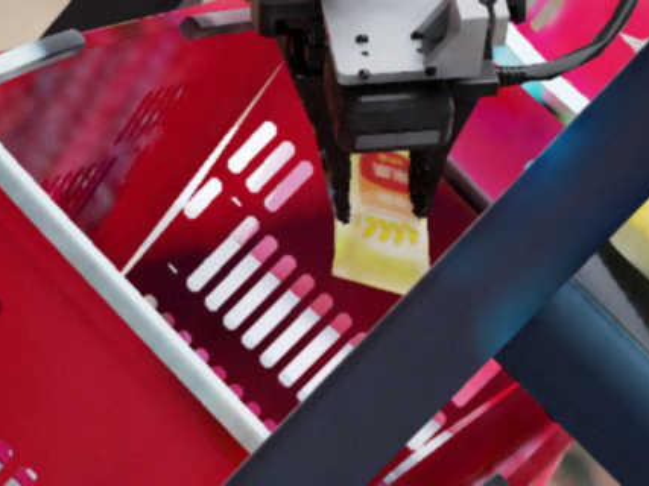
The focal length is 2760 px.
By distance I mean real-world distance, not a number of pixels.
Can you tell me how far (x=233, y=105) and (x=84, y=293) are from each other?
1.155ft

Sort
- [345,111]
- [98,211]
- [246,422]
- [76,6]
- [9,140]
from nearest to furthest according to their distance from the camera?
[246,422]
[345,111]
[9,140]
[98,211]
[76,6]

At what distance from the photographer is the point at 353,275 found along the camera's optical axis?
1071 millimetres

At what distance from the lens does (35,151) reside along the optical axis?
3.601 ft

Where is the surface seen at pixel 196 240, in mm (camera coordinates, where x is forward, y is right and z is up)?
(1279, -59, 1)

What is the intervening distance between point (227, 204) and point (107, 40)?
0.203m

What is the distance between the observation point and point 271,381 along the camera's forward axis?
4.194 ft

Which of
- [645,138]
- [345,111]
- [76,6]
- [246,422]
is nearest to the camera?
[645,138]

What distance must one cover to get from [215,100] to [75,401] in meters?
0.343

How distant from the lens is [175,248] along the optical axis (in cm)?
128.2

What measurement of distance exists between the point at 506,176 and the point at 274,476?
2.059ft

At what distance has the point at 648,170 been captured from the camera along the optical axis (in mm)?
782

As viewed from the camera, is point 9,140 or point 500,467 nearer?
point 9,140

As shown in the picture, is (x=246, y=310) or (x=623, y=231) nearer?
(x=623, y=231)

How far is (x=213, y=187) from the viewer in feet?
5.134

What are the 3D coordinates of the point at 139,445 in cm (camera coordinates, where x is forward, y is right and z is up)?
(93.8, -6.3, -6.9)

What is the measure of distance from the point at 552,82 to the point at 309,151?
7.38 inches

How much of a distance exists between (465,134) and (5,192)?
55.6 cm

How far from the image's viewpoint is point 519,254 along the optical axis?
798 mm

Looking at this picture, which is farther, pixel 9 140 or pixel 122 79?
pixel 122 79

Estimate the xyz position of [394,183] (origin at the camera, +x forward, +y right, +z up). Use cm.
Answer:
(110.1, 2.8, 2.4)

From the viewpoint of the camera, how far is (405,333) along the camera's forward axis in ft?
2.666

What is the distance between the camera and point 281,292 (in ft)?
4.170
